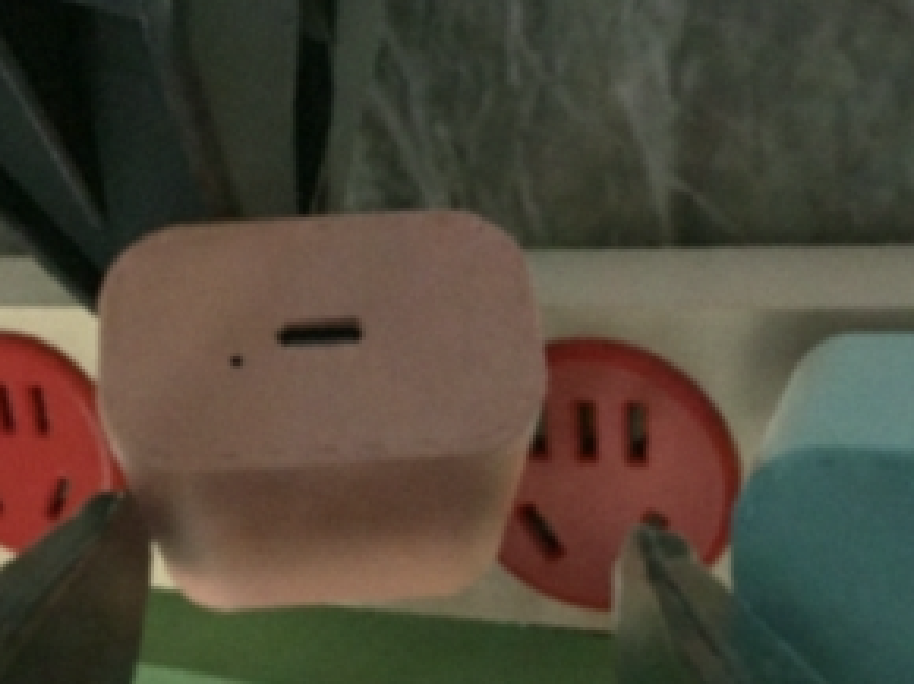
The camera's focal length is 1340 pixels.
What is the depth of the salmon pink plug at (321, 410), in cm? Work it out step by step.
True size ≈ 4.1 cm
Edge pixels: (101, 423), (541, 398)
Apparent size = √((541 − 101)² + (423 − 398)²) = 441 px
Distance from the camera = focal length × true size / apparent size = 1340 × 4.1 / 441 = 12.5 cm
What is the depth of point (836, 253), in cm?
17.5
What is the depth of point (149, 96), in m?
0.142
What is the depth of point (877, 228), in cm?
17.8
